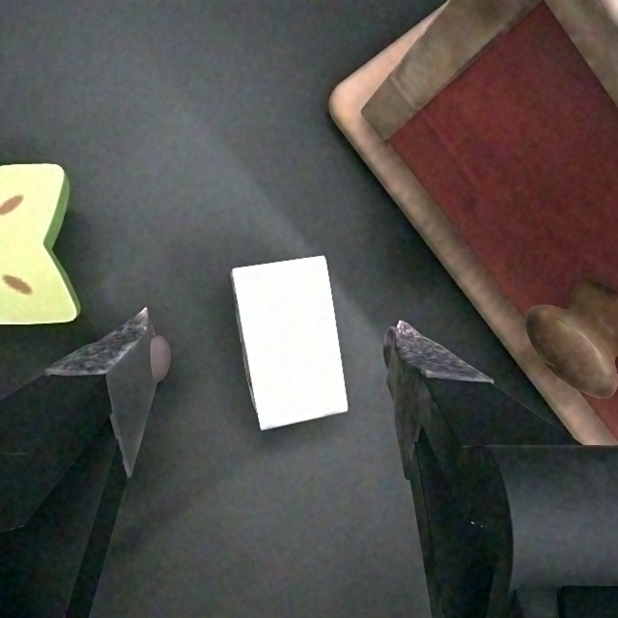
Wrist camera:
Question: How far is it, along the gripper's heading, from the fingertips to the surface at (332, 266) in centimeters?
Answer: 3.7

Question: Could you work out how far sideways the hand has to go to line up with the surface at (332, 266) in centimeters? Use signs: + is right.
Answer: 1.4

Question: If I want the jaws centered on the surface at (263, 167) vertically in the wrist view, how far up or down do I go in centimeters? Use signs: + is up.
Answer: 3.0

